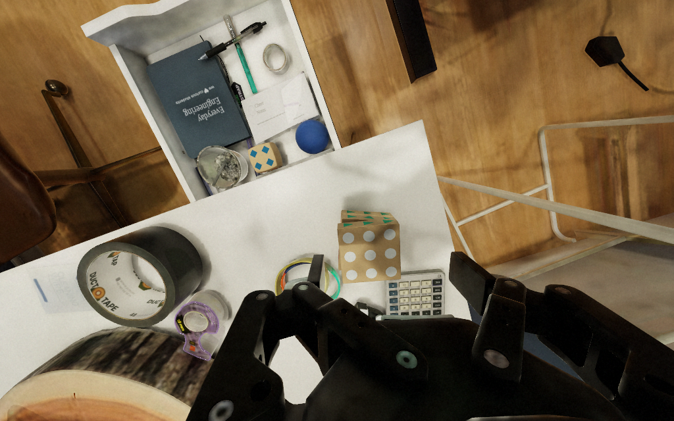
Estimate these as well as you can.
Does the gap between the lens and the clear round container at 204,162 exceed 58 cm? No
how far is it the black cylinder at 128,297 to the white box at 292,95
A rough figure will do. Somewhere around 0.39 m.
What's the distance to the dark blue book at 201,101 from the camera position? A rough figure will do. The camera is 0.44 m from the dark blue book at 201,101.
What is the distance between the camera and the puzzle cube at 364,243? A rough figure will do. 0.21 m.
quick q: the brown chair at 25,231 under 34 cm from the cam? No
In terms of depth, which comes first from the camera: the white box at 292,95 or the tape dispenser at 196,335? The nearer one is the tape dispenser.
